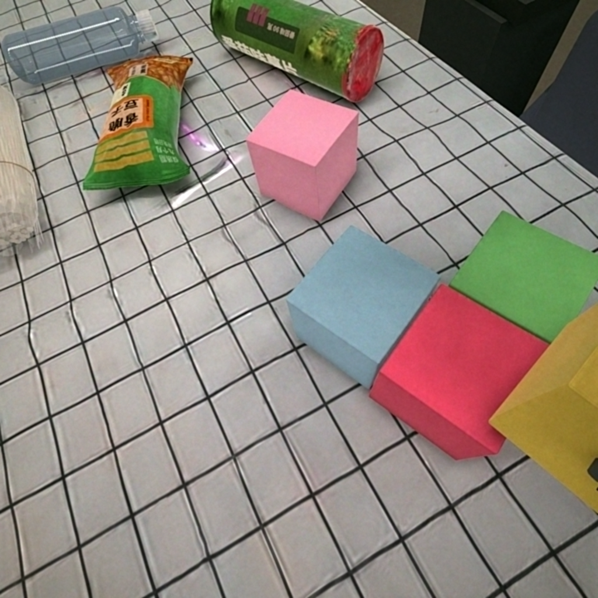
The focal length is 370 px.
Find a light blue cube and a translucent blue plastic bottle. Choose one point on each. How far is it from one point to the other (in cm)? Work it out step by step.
Light blue cube: pixel (337, 316), depth ~ 22.7 cm
Translucent blue plastic bottle: pixel (91, 49), depth ~ 45.3 cm
Offset in the image plane ~ 42.0 cm
Depth offset = 45.3 - 22.7 = 22.6 cm
Straight-line distance = sqrt(offset in the image plane**2 + depth offset**2) = sqrt(42.0**2 + 22.6**2) = 47.7 cm
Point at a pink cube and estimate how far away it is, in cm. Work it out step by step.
Position in the image: (289, 171)
Edge pixels: (278, 201), (327, 101)
Size in pixels = sqrt((327 - 278)**2 + (201 - 101)**2) = 111 px
True size ~ 9.4 cm
Depth = focal length * true size / size in pixels = 370 * 9.4 / 111 = 31.3 cm
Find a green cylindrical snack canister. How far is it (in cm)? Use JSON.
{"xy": [272, 30], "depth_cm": 39.8}
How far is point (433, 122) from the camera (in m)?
0.387
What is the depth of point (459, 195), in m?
0.343
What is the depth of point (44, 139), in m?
0.435
